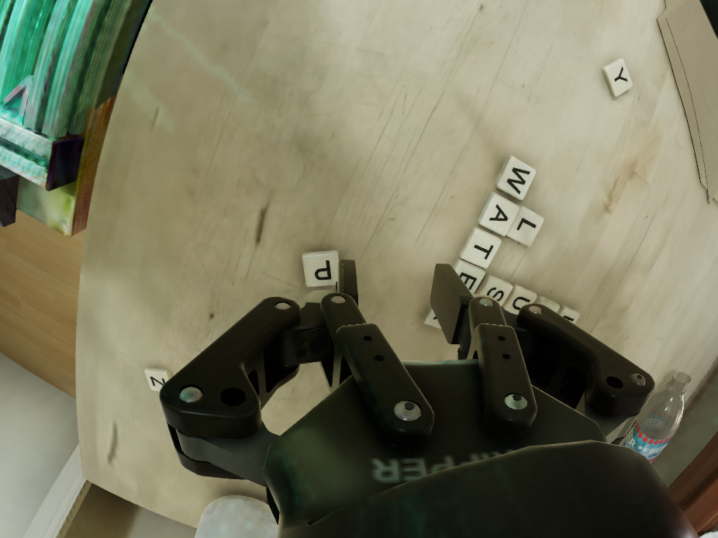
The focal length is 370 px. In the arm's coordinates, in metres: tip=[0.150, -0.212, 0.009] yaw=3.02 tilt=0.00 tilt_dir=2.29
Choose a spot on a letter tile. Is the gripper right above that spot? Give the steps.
Letter tile: at (491, 218)
Going straight down, the gripper lands at: (384, 256)
Gap right in the picture ≈ 0.057 m
Gap up in the picture ≈ 0.025 m
Picture right, in the arm's axes = (cos(yaw), sin(yaw)) = (cos(3.02), sin(3.02)) = (-0.993, 0.121)
Picture up, in the arm's axes = (-sin(yaw), cos(yaw)) = (-0.121, -0.993)
Move = gap right × picture right + gap up × picture up = 0.057 × (-0.993, 0.121) + 0.025 × (-0.121, -0.993) = (-0.060, -0.018) m
Goal = tip + move = (0.150, -0.212) + (-0.060, -0.018) = (0.090, -0.230) m
Distance to move = √((-0.060)² + (-0.018)²) = 0.063 m
Lined up (within 0.02 m)? 0.063 ≥ 0.02, so no
